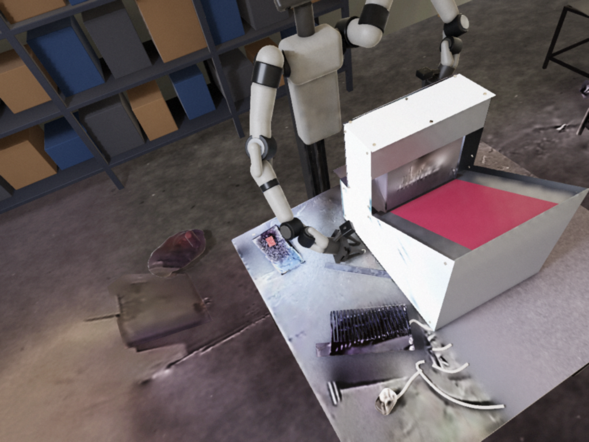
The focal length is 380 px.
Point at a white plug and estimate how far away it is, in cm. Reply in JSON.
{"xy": [383, 407], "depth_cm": 97.8}
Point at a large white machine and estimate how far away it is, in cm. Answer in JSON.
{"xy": [415, 152], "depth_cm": 104.5}
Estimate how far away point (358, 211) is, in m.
1.251
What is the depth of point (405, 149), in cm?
102.1
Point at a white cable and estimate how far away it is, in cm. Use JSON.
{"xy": [470, 406], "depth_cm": 96.2}
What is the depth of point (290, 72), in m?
1.246
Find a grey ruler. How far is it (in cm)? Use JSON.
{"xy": [385, 273], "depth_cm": 124.7}
